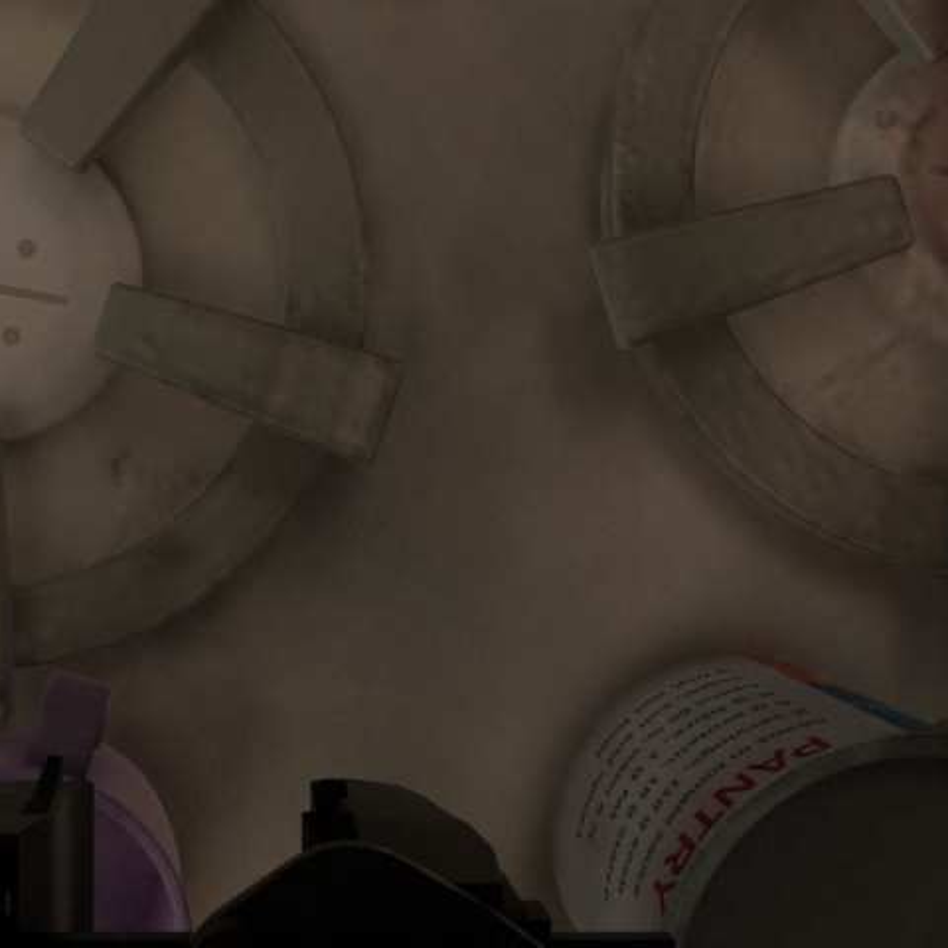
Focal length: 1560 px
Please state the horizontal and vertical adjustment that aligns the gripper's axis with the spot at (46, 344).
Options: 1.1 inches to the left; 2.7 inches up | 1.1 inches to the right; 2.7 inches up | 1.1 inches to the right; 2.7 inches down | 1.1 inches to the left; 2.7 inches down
1.1 inches to the left; 2.7 inches up
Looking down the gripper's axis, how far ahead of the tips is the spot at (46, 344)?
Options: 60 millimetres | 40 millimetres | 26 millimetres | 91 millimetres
60 millimetres
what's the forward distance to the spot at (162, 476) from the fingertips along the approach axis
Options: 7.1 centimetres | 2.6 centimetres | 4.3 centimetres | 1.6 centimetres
7.1 centimetres
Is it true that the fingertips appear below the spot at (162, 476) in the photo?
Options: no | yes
yes
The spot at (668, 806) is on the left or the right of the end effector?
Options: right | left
right
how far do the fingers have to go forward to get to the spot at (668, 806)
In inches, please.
0.6 inches
